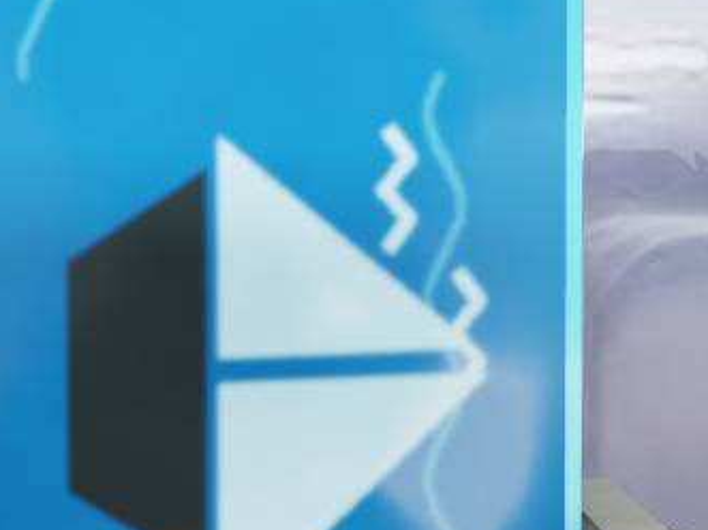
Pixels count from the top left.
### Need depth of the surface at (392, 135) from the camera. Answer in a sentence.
The depth at the surface at (392, 135) is 113 mm.

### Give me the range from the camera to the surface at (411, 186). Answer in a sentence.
From the lens, the surface at (411, 186) is about 113 mm away.

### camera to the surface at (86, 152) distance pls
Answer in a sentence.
The estimated depth of the surface at (86, 152) from the camera is 112 mm.

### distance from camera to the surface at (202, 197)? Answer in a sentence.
Seen from the camera, the surface at (202, 197) lies at a depth of 112 mm.

